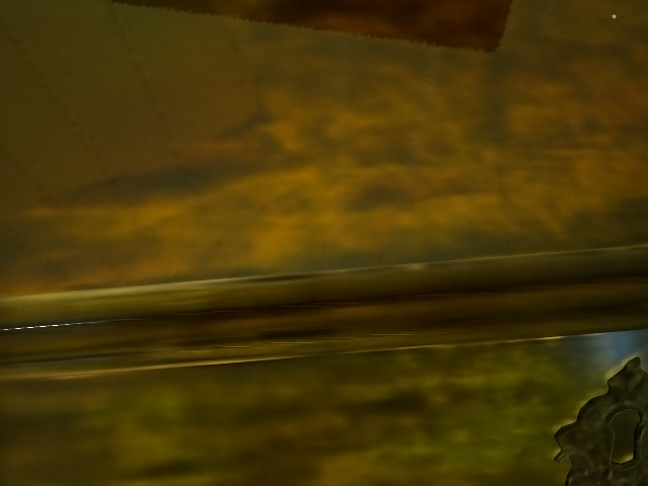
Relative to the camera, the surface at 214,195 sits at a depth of 0.160 m.
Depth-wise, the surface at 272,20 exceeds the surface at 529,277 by 0.043 m.
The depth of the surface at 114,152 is 0.168 m.
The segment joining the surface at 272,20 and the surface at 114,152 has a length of 0.071 m.
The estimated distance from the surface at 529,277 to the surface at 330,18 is 0.110 m.
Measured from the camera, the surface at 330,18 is 0.190 m away.
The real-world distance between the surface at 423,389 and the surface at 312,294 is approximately 0.038 m.
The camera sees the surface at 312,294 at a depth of 0.148 m.
